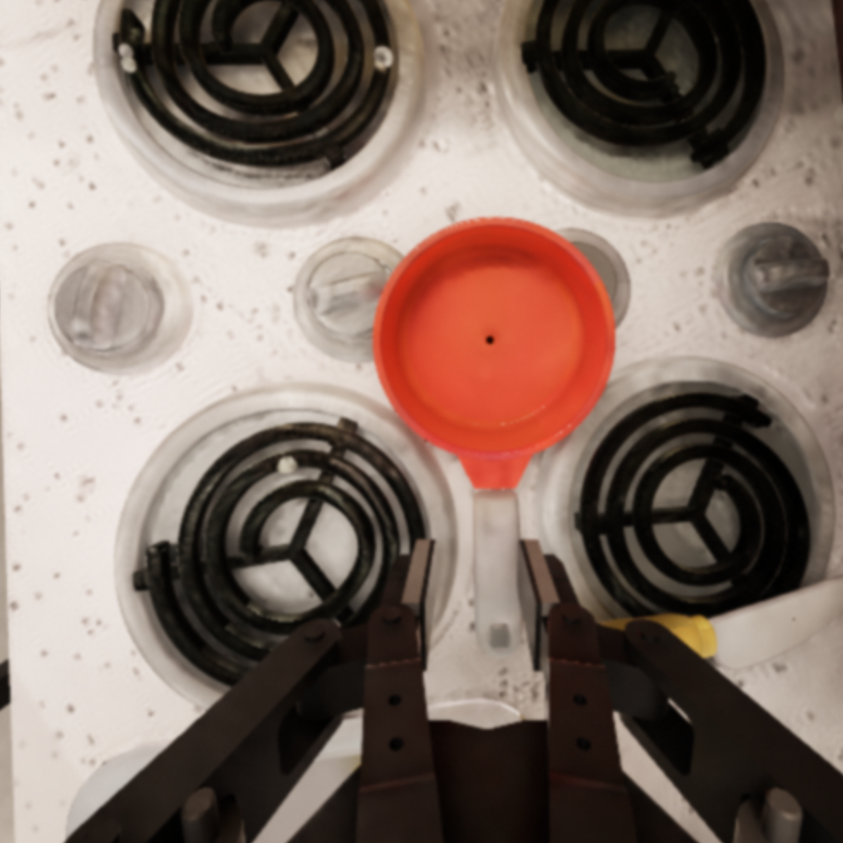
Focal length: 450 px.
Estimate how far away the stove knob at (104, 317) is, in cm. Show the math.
True size ≈ 3.5 cm
Opposite edges: (93, 352), (122, 266)
Size in pixels = √((122 − 93)² + (352 − 266)²) = 91 px
Depth = focal length × true size / size in pixels = 450 × 3.5 / 91 = 17.3 cm
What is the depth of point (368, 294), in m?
0.178
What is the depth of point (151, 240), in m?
0.189
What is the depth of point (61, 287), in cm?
17.4
